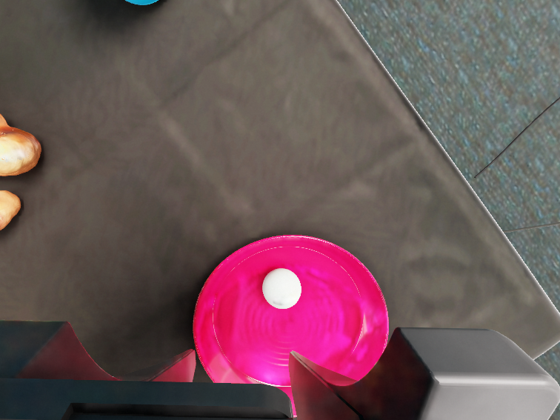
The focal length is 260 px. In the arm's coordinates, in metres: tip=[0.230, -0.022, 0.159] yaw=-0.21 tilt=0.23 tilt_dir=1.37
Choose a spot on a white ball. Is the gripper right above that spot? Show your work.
White ball: at (279, 292)
Where the gripper would land: (246, 271)
Offset right in the picture ≈ 0.029 m
Offset up in the picture ≈ -0.004 m
Picture right, in the arm's axes = (cos(yaw), sin(yaw)) = (cos(-0.21), sin(-0.21)) = (0.978, -0.208)
Picture up, in the arm's axes = (-sin(yaw), cos(yaw)) = (0.208, 0.978)
Move = offset right · picture right + offset up · picture up = 0.029 · (0.978, -0.208) + (-0.004) · (0.208, 0.978) = (0.028, -0.010) m
New position = tip + move = (0.230, -0.022) + (0.028, -0.010) = (0.258, -0.032) m
Distance to move = √(0.028² + (-0.010)²) = 0.030 m
Lined up (within 0.02 m)? 0.030 ≥ 0.02, so no
